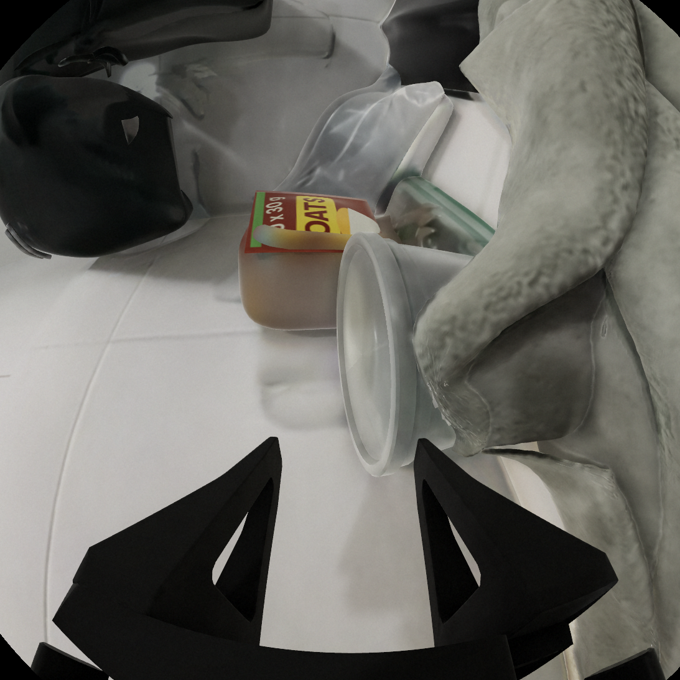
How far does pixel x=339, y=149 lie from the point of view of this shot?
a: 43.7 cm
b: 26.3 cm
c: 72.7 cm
b
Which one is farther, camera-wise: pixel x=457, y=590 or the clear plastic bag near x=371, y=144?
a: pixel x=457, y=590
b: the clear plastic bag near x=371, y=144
b
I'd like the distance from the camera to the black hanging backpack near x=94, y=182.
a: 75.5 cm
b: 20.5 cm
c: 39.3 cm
b
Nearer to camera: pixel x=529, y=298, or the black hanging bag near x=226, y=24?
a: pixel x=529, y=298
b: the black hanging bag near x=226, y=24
a
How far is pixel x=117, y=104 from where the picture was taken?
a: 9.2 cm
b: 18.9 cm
b
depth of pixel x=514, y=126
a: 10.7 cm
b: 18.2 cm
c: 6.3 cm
a
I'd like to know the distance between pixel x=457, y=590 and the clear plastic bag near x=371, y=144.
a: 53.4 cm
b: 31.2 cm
b
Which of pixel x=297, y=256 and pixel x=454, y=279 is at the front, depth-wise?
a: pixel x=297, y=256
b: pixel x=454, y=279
b
